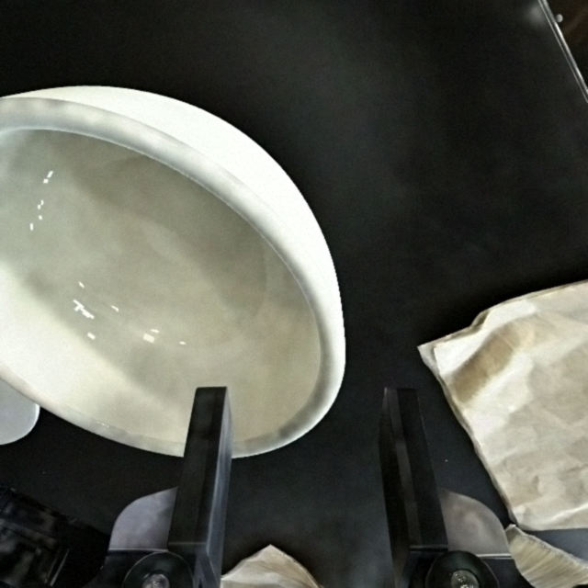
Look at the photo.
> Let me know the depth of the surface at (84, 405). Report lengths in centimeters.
19.3 cm.
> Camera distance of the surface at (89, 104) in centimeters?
10.8 cm.
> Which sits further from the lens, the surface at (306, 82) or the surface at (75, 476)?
The surface at (75, 476).
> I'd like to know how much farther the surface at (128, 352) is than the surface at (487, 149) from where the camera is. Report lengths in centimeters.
5.2 cm.
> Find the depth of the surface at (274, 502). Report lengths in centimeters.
33.7 cm.
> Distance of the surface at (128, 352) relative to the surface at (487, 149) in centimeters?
15.0 cm.
